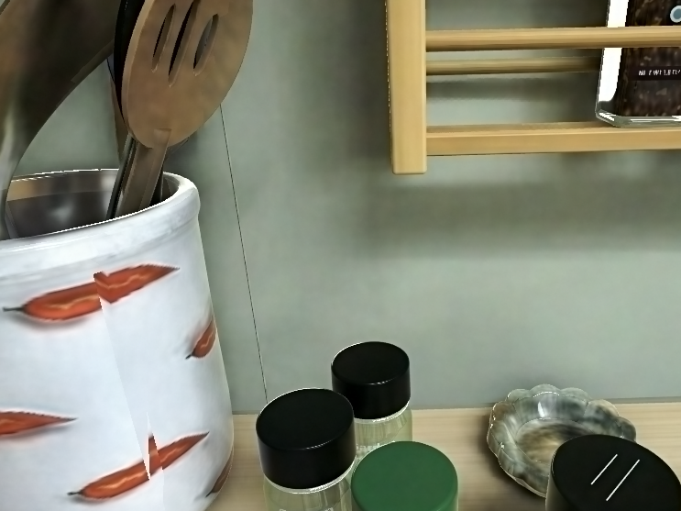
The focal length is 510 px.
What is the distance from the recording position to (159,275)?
0.803ft

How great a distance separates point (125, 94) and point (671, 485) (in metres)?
0.236

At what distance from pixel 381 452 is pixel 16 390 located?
0.492 ft

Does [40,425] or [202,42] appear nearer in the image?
[40,425]

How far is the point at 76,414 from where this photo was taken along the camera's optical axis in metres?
0.235

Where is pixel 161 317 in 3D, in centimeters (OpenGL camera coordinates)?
(-8.0, -2.9, -25.0)

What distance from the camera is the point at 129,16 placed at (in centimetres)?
21.0

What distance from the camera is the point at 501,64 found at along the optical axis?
0.271 m

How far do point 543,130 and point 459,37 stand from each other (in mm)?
67

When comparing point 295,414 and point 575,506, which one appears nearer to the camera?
point 575,506

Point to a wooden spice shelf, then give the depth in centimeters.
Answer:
[516, 139], 23.5 centimeters

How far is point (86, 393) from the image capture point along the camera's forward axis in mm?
234

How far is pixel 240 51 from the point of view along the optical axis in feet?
0.756

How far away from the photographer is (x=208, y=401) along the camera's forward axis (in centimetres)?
28.6

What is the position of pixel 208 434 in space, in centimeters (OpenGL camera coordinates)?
(-6.9, -9.6, -28.8)

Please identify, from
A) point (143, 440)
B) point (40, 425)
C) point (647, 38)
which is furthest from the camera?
point (143, 440)

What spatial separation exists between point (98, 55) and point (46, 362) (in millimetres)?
132

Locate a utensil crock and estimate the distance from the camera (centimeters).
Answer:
(10, 409), 22.8 centimeters

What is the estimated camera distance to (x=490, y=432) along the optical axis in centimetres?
30.2
